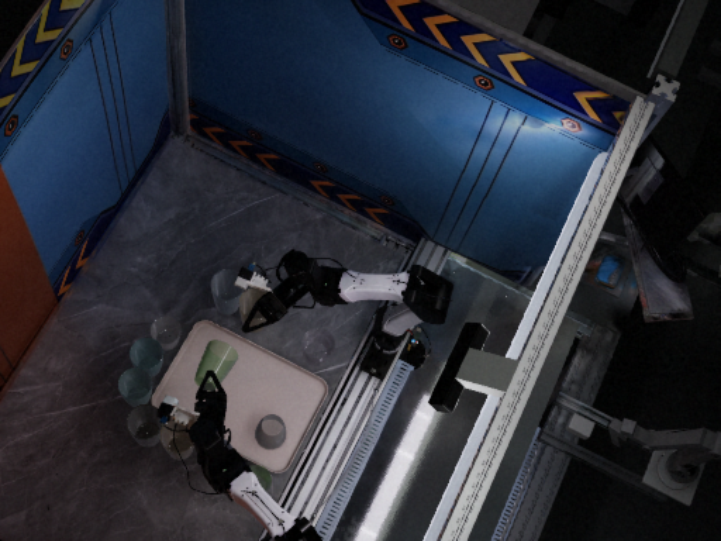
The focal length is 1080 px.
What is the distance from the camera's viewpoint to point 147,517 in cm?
255.9

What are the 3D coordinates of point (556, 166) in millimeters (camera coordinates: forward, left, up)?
(2348, -427, 225)

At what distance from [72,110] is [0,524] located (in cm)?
98.6

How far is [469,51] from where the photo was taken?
213.7cm

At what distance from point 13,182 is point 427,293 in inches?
35.50

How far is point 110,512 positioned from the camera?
100.53 inches

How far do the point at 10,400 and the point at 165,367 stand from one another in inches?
14.86

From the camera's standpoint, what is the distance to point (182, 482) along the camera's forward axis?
259.9cm

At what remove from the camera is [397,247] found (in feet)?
9.558

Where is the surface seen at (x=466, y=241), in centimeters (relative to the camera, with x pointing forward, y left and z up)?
(281.9, -27.7, 7.5)

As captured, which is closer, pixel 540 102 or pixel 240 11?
pixel 540 102

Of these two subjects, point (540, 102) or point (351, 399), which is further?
point (351, 399)

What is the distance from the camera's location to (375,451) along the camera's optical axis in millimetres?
2688

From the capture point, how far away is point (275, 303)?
97.63 inches

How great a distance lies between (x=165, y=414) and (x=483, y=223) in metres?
0.915

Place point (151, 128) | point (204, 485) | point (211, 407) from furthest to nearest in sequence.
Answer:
point (151, 128), point (204, 485), point (211, 407)

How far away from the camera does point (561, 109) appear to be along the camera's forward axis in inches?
85.05

